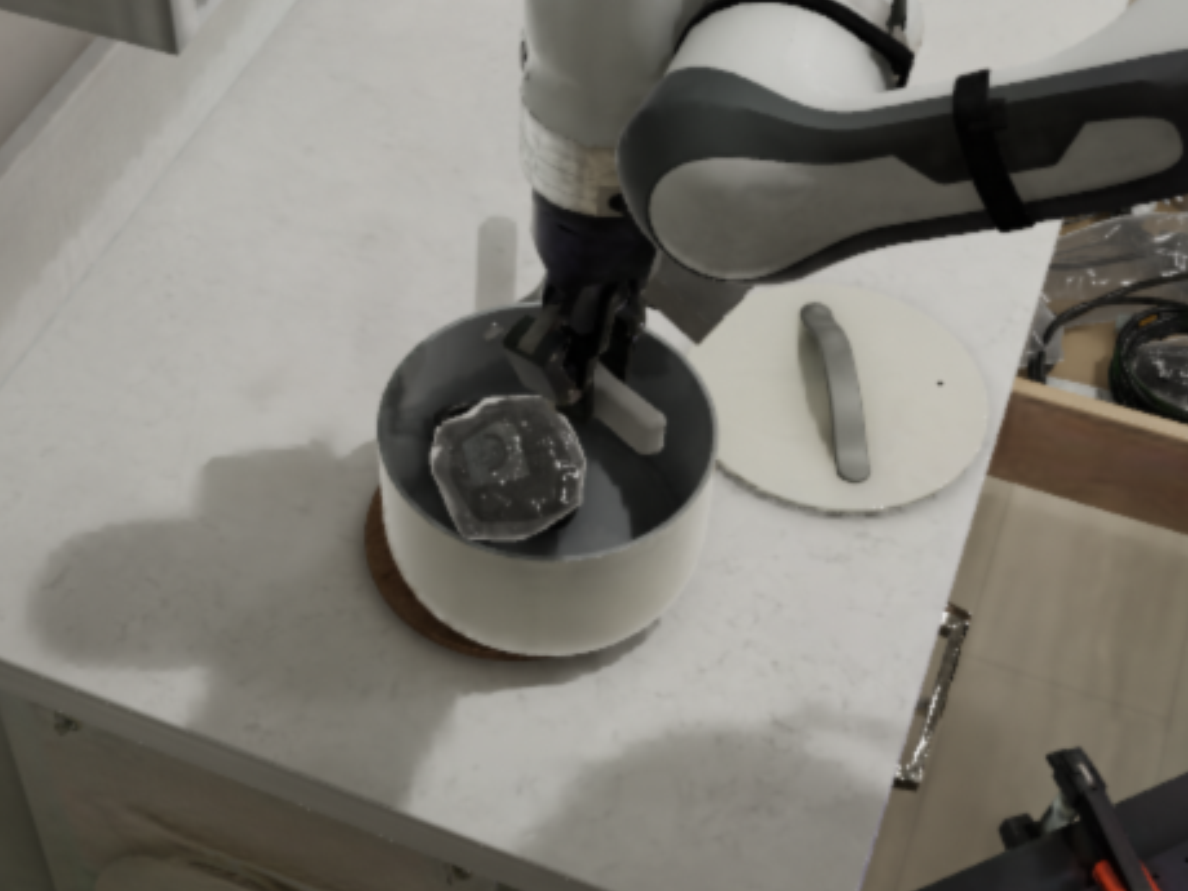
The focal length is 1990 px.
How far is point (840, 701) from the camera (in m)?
1.168
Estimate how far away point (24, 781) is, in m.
1.379
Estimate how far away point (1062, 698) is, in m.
2.256
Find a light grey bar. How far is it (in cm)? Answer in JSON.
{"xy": [644, 435], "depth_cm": 109.1}
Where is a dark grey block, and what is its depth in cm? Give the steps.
Pixel: (491, 476)
Edges: (434, 475), (585, 460)
Span in the image = √((585 − 434)² + (475 − 460)²) = 152 px
Physical span ≈ 9.3 cm
Depth = focal length × physical span / span in the image = 1990 × 9.3 / 152 = 121.8 cm
